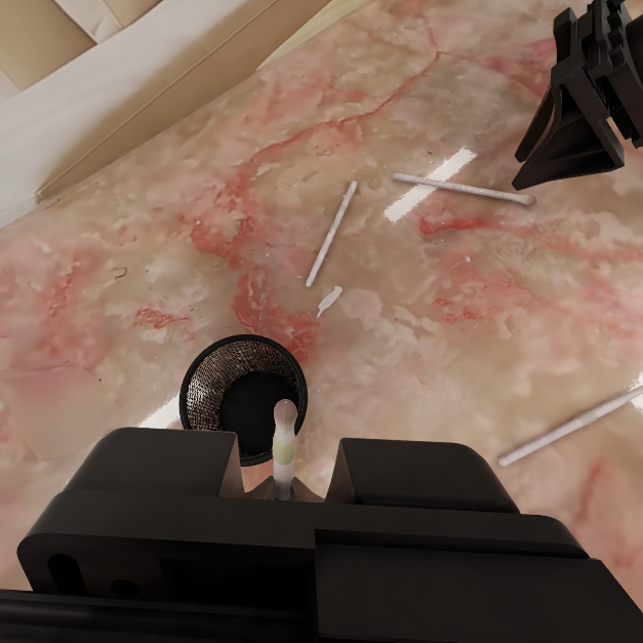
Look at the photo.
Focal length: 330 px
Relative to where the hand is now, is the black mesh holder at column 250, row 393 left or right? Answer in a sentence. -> From the hand's current position, the black mesh holder at column 250, row 393 is to the left.
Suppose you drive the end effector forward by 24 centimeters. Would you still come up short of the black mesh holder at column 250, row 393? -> No.
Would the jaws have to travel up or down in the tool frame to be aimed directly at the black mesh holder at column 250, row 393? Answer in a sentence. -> In gripper coordinates, the vertical direction toward the black mesh holder at column 250, row 393 is down.
